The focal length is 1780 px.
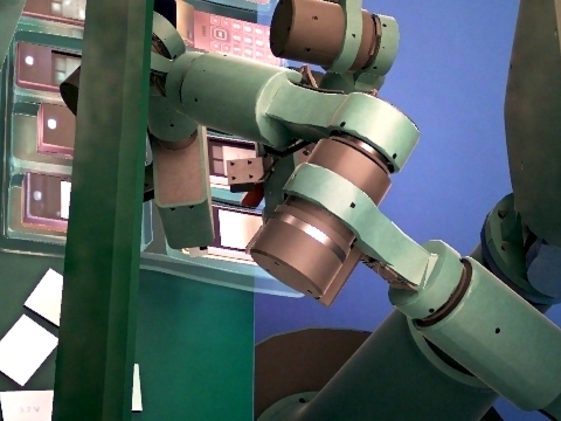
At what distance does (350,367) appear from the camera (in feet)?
6.774

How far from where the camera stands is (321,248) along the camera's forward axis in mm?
1203

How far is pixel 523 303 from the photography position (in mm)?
1287

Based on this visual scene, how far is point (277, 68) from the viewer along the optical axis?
1.316 meters

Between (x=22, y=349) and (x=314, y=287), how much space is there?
18.27 inches

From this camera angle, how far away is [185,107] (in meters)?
1.365

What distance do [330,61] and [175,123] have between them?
5.95 inches

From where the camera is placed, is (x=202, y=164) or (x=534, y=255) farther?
(x=534, y=255)

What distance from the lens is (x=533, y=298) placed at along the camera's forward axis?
1.802m

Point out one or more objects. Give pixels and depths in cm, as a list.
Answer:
- white rectangular card [28, 343]: 159.5 cm

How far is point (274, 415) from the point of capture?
227.5cm

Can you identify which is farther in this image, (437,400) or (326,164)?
(437,400)

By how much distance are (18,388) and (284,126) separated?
0.411 metres

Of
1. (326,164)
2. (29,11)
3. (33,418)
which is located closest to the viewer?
(326,164)

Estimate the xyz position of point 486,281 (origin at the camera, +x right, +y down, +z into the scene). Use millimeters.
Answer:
(147, 50, 1266)

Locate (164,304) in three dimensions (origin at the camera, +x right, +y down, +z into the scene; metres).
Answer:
(-0.109, 0.088, 1.677)

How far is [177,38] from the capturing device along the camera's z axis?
1.454 m

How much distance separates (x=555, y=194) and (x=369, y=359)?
517mm
